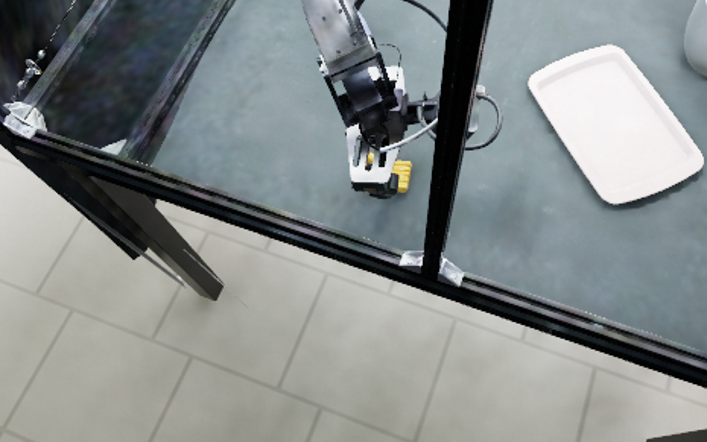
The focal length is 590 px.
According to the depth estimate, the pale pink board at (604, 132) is 77.5 centimetres from the camera.
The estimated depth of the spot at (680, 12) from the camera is 84.8 centimetres.
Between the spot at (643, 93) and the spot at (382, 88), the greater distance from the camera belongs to the spot at (643, 93).
